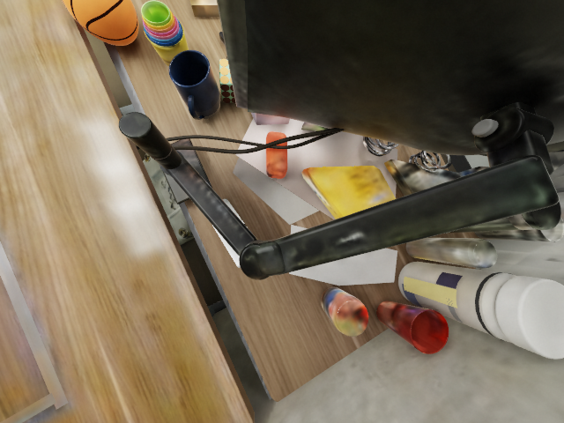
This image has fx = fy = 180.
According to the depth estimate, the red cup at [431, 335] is 14.4in from the camera.
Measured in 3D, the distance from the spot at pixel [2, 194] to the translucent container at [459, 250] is 33.7in.
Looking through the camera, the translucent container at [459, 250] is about 13.6in away.
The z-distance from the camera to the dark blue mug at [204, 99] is 14.7in.
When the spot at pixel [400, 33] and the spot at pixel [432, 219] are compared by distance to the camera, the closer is the spot at pixel [400, 33].
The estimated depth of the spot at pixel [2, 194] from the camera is 12.5in.
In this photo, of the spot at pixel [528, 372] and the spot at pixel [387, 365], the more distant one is the spot at pixel [387, 365].
